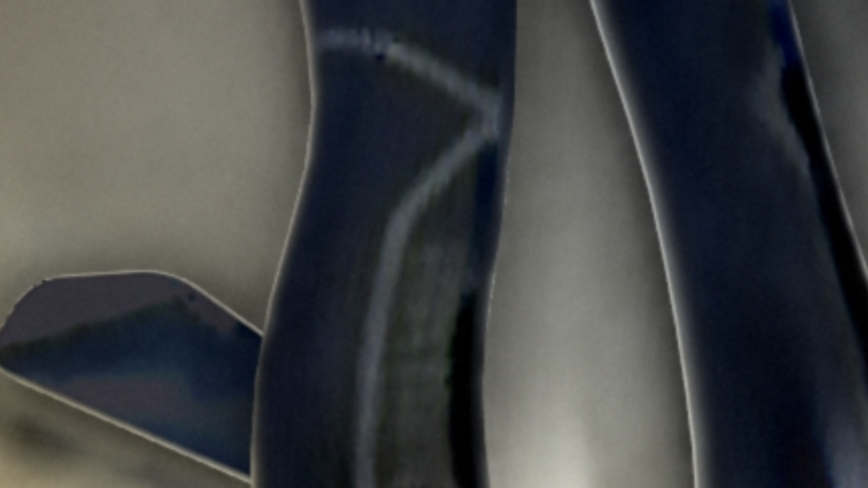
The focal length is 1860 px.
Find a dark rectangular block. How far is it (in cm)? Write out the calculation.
Position in the image: (69, 345)
Edge pixels: (115, 425), (180, 278)
Size in pixels = sqrt((180 - 115)^2 + (425 - 278)^2) = 161 px
True size: about 1.6 cm
Depth = focal length * true size / size in pixels = 1860 * 1.6 / 161 = 18.5 cm
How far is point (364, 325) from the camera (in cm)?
16.6
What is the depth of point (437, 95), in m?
0.17
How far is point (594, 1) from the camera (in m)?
0.19
